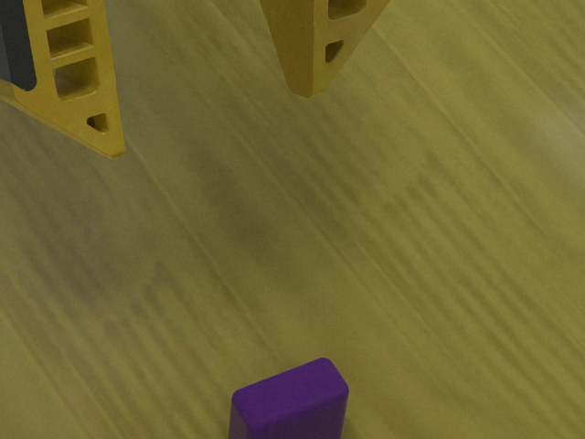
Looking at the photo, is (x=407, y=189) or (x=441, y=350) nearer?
(x=441, y=350)

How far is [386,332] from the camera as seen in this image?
0.59 m

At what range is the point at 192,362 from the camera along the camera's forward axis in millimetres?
580

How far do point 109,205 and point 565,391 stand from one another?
0.14 m

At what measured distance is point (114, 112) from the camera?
502mm

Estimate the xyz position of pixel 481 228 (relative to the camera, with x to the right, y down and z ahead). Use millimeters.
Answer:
(56, 3, 622)

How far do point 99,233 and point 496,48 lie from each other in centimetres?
15.1

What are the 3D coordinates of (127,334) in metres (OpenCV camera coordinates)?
(-0.046, 0.032, 0.585)

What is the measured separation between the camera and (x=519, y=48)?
2.216 ft

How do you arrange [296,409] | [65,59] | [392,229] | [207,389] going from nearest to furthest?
[65,59] < [296,409] < [207,389] < [392,229]

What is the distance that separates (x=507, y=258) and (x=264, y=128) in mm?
87

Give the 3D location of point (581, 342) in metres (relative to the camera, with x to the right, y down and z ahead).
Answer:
(0.083, 0.035, 0.595)

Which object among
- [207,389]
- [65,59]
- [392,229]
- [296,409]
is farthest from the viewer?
[392,229]

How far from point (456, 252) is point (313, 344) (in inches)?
2.21

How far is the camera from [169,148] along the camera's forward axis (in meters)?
0.63

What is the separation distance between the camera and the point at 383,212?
623 millimetres

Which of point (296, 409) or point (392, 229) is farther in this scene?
point (392, 229)

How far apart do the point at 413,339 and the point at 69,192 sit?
0.368 feet

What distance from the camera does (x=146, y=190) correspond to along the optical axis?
0.62 meters

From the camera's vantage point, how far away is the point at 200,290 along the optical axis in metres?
0.60

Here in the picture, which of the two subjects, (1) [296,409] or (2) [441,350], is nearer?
(1) [296,409]

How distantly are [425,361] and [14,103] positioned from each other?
15.1cm

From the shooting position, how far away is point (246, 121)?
644mm
